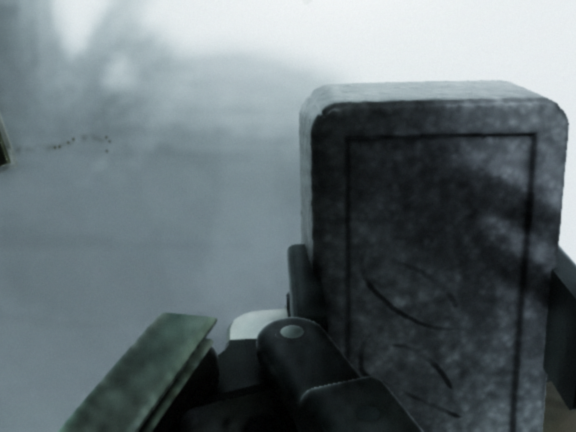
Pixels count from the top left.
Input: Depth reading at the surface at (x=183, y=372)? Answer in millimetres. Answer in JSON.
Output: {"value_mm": 109}
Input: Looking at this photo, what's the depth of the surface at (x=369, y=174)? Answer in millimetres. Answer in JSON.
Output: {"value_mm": 143}
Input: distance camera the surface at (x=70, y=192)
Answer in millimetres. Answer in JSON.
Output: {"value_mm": 292}
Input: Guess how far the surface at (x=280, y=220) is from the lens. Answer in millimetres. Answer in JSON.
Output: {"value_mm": 276}
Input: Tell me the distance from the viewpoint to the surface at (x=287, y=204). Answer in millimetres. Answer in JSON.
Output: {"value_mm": 275}
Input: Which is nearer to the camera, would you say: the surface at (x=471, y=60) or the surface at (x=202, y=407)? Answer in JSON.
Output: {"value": "surface at (x=202, y=407)"}
